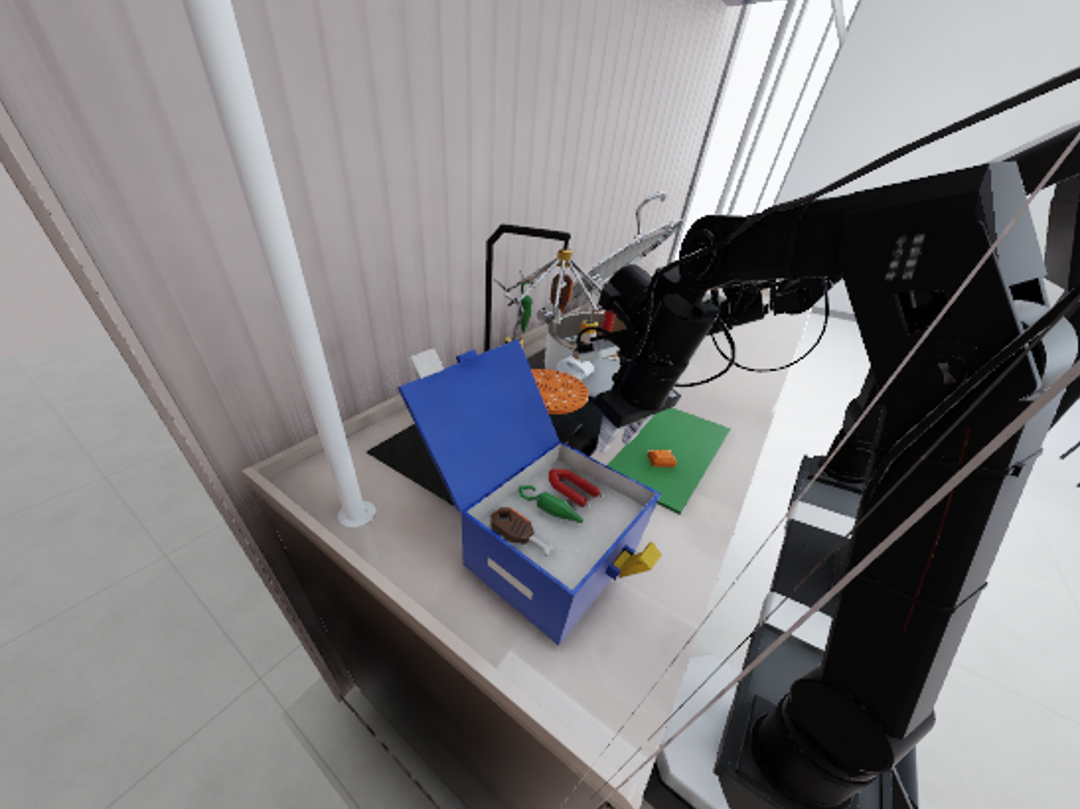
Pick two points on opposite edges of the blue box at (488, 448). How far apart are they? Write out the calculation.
Real size ≈ 34.7 cm
Endpoints: (411, 365), (609, 580)
Size in pixels = sqrt((609 - 411)^2 + (580 - 365)^2) = 292 px
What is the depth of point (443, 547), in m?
0.560
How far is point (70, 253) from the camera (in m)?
0.409
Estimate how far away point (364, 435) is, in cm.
76.9
